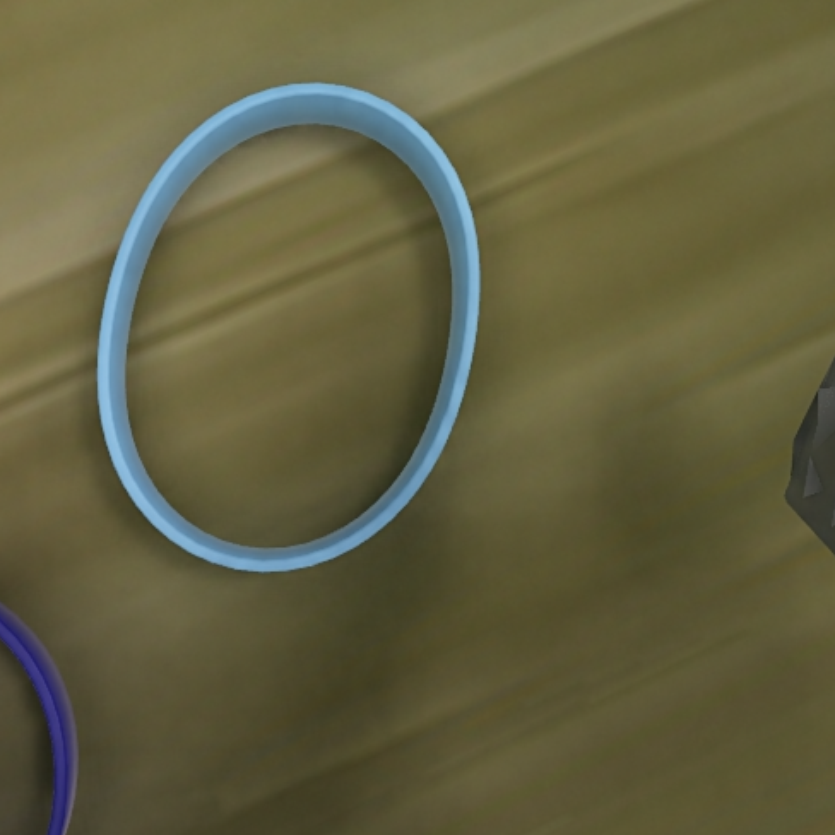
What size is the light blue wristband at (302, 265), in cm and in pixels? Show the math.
Physical span ~ 7.3 cm
Edges: (235, 569), (342, 85)
Span in pixels = sqrt((342 - 235)**2 + (569 - 85)**2) = 496 px
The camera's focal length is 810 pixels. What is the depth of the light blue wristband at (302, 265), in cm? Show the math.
Distance from the camera = focal length * physical span / span in pixels = 810 * 7.3 / 496 = 11.9 cm
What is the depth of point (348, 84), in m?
0.131
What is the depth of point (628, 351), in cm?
13.1
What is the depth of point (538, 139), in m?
0.131
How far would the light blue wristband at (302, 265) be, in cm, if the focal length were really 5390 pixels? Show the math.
Distance from the camera = focal length * physical span / span in pixels = 5390 * 7.3 / 496 = 79.3 cm
